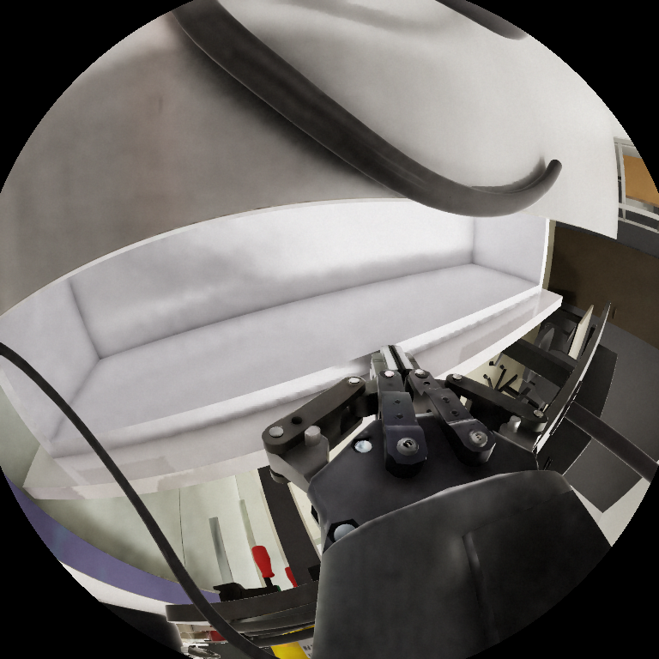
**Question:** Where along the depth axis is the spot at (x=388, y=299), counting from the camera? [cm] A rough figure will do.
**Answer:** Maybe 25cm.

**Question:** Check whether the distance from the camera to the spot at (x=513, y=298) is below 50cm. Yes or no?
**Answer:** Yes

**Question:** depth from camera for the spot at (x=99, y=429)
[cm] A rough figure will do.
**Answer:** Roughly 10cm.

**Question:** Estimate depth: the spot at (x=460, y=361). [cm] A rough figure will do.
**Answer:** It's about 17cm away.

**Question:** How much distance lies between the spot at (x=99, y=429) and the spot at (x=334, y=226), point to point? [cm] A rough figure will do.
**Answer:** Somewhere around 28cm.

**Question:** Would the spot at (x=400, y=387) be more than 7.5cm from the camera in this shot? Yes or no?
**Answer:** Yes

